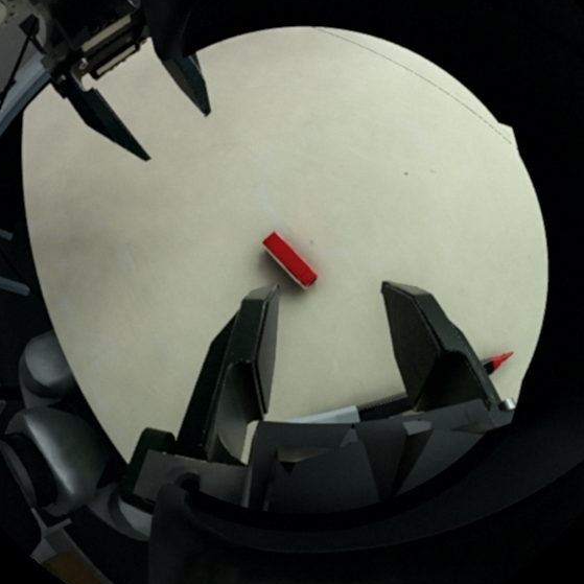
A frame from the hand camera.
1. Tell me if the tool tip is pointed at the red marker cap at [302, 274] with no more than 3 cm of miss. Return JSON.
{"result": true}
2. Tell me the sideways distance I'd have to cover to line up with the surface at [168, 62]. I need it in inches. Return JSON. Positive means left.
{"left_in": 3.4}
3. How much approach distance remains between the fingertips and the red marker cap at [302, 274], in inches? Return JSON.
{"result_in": 1.1}
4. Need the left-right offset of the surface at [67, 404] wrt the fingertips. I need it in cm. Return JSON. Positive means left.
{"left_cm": 31.7}
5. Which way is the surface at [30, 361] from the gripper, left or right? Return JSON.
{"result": "left"}
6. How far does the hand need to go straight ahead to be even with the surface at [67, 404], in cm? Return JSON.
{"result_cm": 1.5}
